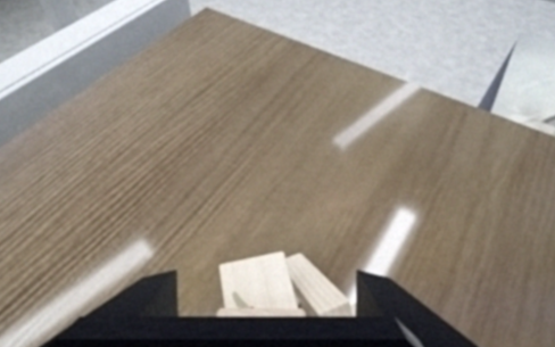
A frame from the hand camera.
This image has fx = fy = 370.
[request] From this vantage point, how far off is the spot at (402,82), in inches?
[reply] Roughly 12.5 inches
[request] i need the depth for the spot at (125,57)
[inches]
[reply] Roughly 14.5 inches
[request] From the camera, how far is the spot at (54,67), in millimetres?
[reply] Roughly 308 millimetres
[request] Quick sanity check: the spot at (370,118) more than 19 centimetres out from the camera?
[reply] Yes
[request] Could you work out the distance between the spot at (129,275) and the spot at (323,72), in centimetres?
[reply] Roughly 22.2 centimetres
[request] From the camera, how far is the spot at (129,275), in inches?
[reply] Roughly 8.3 inches
